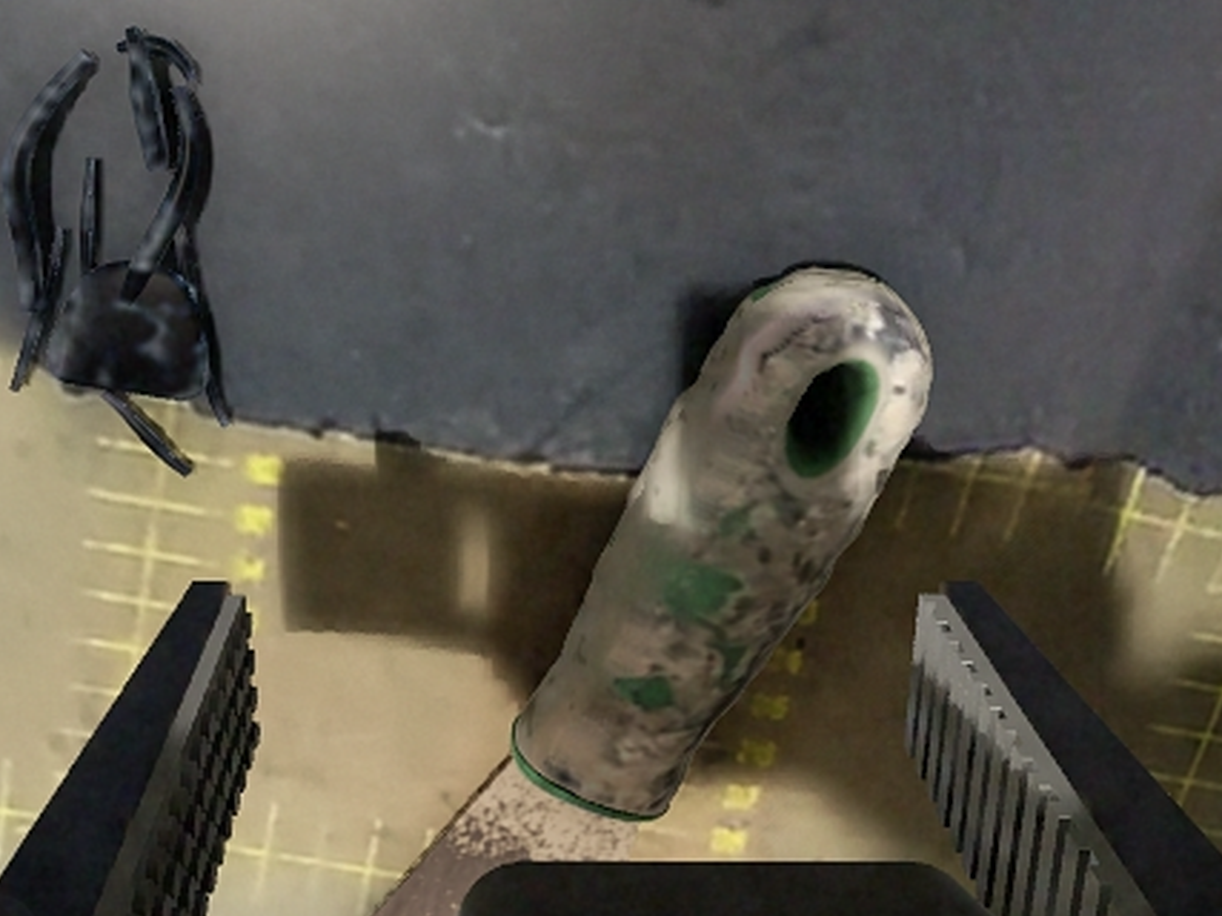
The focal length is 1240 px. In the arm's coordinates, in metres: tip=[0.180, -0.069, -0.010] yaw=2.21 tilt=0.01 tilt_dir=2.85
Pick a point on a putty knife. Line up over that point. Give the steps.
Putty knife: at (636, 648)
Where the gripper would land: (553, 417)
Gap right in the picture ≈ 0.014 m
Gap up in the picture ≈ -0.034 m
Picture right, in the arm's axes = (cos(yaw), sin(yaw)) = (cos(2.21), sin(2.21)) = (-0.597, 0.803)
Picture up, in the arm's axes = (-sin(yaw), cos(yaw)) = (-0.803, -0.597)
Move = gap right × picture right + gap up × picture up = 0.014 × (-0.597, 0.803) + (-0.034) × (-0.803, -0.597) = (0.019, 0.032) m
Goal = tip + move = (0.180, -0.069) + (0.019, 0.032) = (0.199, -0.037) m
Length of the move = √(0.019² + 0.032²) = 0.037 m
Already lined up (within 0.02 m)? 0.037 ≥ 0.02, so no
